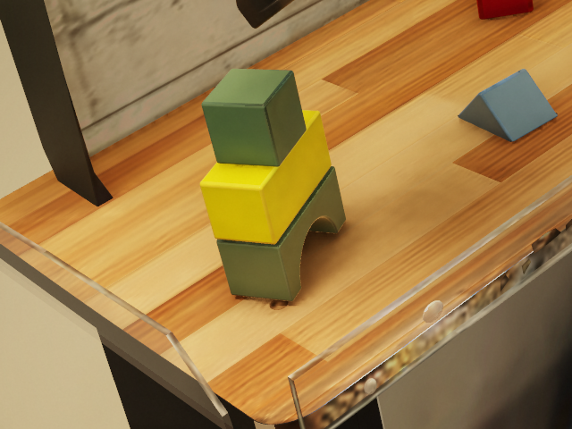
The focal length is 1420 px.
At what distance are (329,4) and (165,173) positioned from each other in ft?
0.54

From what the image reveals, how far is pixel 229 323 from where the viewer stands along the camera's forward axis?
0.59 meters

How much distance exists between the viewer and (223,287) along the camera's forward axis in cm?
61.2

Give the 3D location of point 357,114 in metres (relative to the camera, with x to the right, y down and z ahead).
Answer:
(0.036, -0.050, 0.714)

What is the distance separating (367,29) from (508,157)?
16.9 cm

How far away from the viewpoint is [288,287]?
58.6cm

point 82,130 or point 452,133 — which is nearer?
point 452,133

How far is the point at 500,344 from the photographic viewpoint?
624 millimetres

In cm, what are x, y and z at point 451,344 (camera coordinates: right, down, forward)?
(7.0, 5.5, 60.1)

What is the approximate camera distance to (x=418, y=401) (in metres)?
0.60

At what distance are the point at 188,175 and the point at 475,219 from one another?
155 millimetres

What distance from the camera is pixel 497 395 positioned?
2.080ft

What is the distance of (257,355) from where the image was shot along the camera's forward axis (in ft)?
1.86

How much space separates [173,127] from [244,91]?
181 mm

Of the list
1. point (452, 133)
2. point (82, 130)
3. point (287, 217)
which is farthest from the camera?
point (82, 130)

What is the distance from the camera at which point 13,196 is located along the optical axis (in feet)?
2.35

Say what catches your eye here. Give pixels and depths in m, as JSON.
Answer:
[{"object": "green block", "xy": [239, 102], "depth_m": 0.558}, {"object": "yellow block", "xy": [239, 207], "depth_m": 0.569}, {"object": "blue block", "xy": [508, 113], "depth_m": 0.665}, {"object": "green arch", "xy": [253, 271], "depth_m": 0.588}]

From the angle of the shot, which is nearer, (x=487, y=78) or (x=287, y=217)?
(x=287, y=217)
